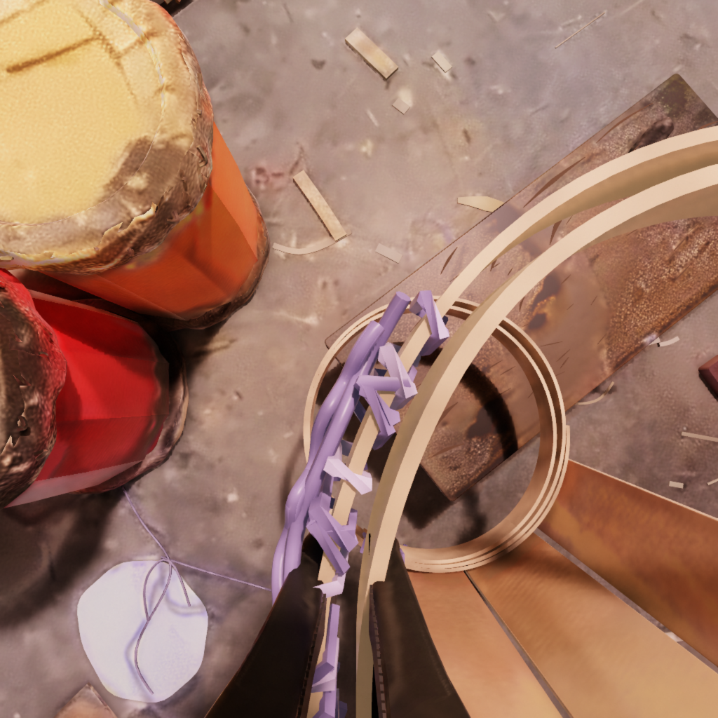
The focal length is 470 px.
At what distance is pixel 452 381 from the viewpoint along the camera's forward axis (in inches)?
3.16

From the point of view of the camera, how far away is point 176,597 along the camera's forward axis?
1.526ft

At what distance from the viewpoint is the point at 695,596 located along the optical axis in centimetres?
19.6

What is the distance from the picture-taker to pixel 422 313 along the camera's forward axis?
103 millimetres

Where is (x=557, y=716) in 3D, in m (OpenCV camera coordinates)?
(0.081, 0.145, 0.191)

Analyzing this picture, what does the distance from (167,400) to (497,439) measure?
0.307 meters

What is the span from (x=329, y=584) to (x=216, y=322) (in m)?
0.434

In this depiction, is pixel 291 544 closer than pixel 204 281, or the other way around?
pixel 291 544

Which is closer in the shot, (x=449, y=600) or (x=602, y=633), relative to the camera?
(x=602, y=633)

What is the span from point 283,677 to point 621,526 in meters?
0.247

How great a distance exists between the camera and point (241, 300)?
1.572ft

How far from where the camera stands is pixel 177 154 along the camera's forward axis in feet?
0.847

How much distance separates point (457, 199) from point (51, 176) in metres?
0.377

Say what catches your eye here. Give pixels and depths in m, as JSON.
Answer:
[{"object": "white paper disc", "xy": [113, 648], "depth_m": 0.460}, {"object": "small wood offcut", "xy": [362, 47], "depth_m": 0.513}]

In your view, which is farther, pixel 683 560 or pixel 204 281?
pixel 204 281

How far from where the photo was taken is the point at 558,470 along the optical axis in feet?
1.025

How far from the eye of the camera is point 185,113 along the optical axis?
261 mm

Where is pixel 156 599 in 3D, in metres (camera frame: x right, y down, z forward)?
(-0.200, 0.237, 0.465)
